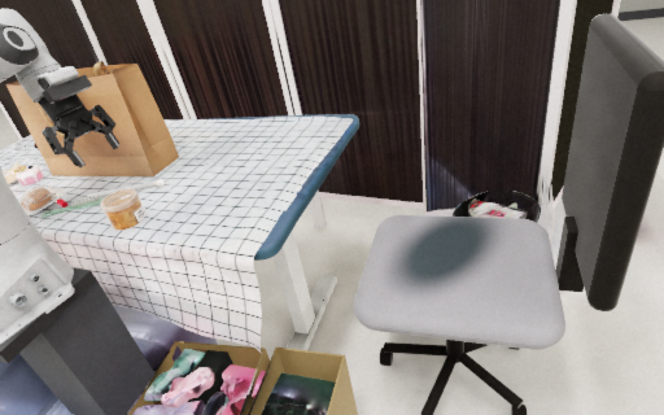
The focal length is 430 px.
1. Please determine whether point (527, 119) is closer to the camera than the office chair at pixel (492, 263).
Nope
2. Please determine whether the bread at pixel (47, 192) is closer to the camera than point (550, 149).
Yep
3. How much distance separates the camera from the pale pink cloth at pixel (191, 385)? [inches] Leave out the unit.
40.7
